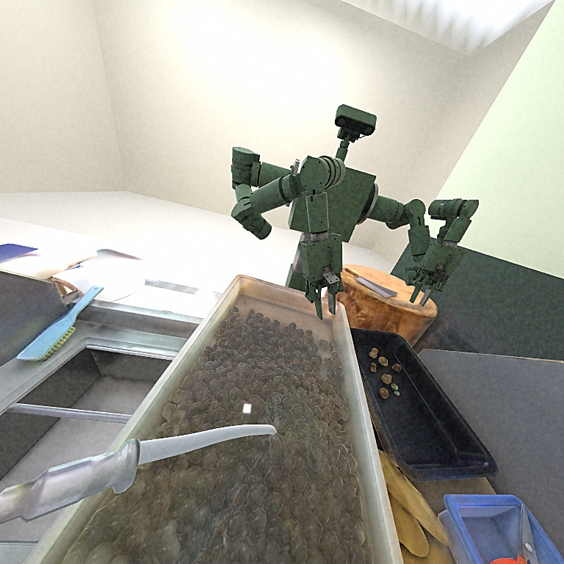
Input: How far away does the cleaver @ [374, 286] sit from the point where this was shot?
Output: 1126 mm.
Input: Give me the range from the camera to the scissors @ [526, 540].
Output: 278 mm.
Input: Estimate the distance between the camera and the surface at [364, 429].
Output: 322 mm.
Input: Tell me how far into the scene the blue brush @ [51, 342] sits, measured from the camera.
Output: 428 mm.
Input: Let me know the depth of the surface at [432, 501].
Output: 328 mm.
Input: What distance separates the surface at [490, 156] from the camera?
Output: 1090 mm.
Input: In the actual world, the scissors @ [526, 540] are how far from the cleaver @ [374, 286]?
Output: 961 mm.
